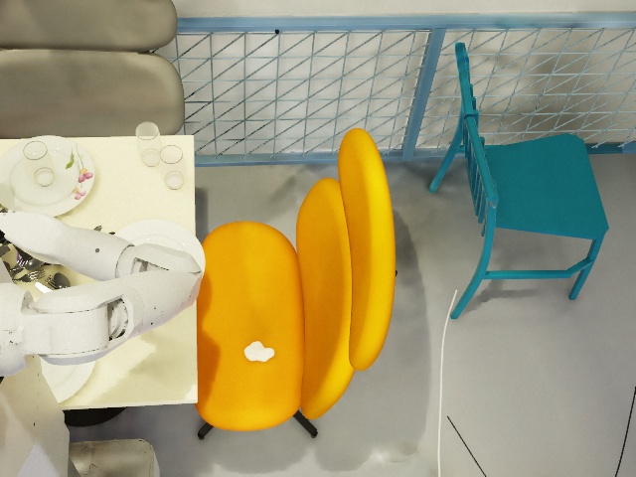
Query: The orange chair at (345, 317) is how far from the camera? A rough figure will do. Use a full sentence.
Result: The orange chair at (345, 317) appears at a camera distance of 7 ft.
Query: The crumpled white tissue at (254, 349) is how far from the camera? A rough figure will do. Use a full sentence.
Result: The crumpled white tissue at (254, 349) appears at a camera distance of 8 ft.
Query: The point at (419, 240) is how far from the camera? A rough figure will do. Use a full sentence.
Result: The point at (419, 240) appears at a camera distance of 11 ft.
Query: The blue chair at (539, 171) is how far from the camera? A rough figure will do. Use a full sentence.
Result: The blue chair at (539, 171) appears at a camera distance of 10 ft.
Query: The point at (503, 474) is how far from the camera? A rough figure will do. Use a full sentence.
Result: The point at (503, 474) appears at a camera distance of 9 ft.
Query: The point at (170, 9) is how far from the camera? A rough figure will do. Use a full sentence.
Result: The point at (170, 9) appears at a camera distance of 8 ft.
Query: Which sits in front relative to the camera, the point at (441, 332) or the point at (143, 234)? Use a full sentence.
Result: Depth-wise, of the point at (441, 332) and the point at (143, 234), the nearer is the point at (143, 234).
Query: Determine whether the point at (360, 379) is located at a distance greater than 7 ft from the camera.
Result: Yes
